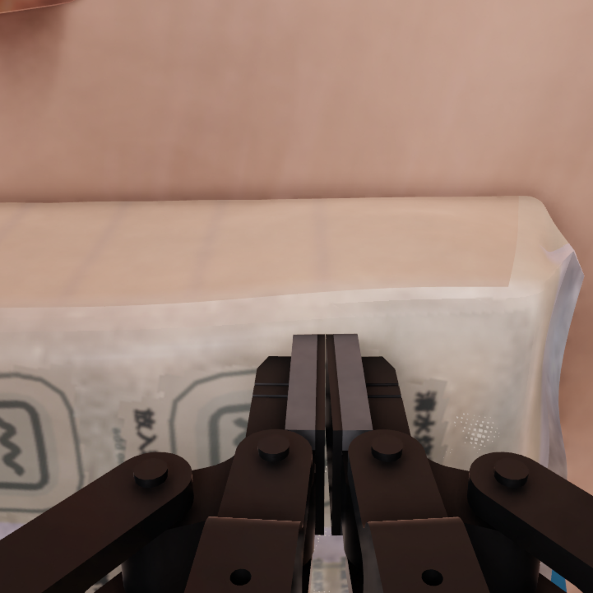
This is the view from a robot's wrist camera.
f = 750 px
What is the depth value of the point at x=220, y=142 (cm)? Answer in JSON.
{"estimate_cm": 20.6}

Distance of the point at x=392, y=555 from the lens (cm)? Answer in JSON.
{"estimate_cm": 9.2}

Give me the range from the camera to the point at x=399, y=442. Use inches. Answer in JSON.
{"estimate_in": 4.6}

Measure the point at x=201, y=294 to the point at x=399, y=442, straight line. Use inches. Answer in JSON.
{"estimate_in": 2.4}

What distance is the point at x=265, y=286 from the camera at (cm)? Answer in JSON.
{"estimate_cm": 16.0}

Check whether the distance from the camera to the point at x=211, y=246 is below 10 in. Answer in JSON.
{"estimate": true}

